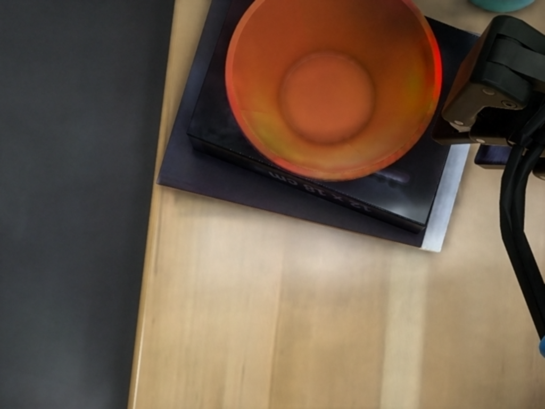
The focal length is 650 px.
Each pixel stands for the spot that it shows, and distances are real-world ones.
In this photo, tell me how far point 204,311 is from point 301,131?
146 millimetres

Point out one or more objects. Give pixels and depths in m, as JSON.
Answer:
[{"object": "orange bowl", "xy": [377, 83], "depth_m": 0.412}]

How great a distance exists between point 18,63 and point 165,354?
4.140 feet

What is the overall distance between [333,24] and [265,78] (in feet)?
0.174

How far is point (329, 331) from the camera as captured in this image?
46.0 centimetres

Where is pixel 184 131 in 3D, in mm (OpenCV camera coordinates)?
(-61, -51, 454)

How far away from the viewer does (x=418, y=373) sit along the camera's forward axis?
18.01 inches

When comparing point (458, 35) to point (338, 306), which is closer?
point (458, 35)

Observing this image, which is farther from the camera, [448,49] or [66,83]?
[66,83]

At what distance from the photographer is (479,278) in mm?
463

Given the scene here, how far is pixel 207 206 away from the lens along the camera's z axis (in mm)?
468

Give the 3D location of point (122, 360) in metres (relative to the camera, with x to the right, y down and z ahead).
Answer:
(-0.336, 0.348, 1.459)

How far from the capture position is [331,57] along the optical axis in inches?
16.51

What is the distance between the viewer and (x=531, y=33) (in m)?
0.234

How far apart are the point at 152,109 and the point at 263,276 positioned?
3.663ft

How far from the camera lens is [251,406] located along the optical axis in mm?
456

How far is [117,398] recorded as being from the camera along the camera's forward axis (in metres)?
1.452

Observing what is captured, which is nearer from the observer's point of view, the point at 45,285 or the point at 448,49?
the point at 448,49
